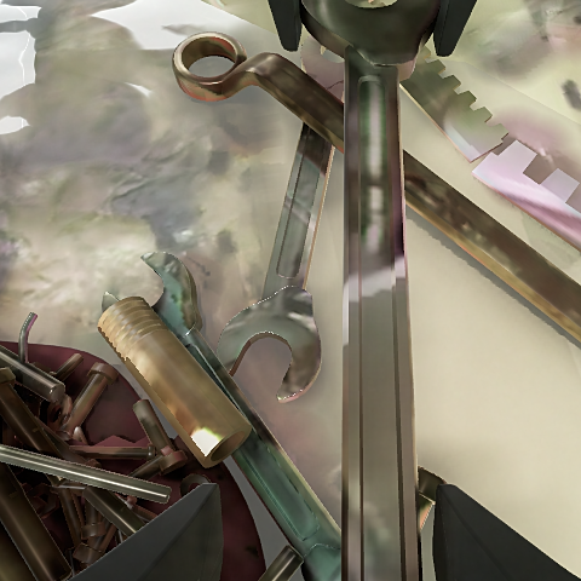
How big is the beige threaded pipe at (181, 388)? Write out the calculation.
Actual size ~ 5.6 cm
Edge pixels: (113, 304), (232, 452)
Apparent size = sqrt((232 - 113)**2 + (452 - 304)**2) = 190 px
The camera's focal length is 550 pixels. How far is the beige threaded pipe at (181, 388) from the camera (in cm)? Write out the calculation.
Distance from the camera = focal length * actual size / apparent size = 550 * 5.6 / 190 = 16.2 cm
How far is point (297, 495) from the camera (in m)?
0.152
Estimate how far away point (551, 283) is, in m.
0.176
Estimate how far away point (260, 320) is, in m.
0.179
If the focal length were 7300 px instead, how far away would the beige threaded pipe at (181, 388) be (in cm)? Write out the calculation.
Distance from the camera = focal length * actual size / apparent size = 7300 * 5.6 / 190 = 215.2 cm
